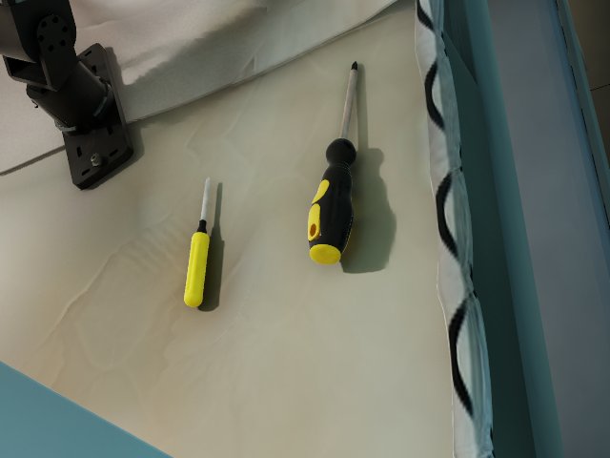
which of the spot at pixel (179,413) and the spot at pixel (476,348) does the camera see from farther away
spot at pixel (179,413)
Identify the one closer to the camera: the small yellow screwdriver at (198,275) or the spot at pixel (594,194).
small yellow screwdriver at (198,275)
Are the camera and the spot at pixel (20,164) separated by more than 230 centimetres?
No
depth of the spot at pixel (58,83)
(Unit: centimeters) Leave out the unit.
88
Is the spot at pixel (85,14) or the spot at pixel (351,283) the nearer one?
spot at pixel (351,283)
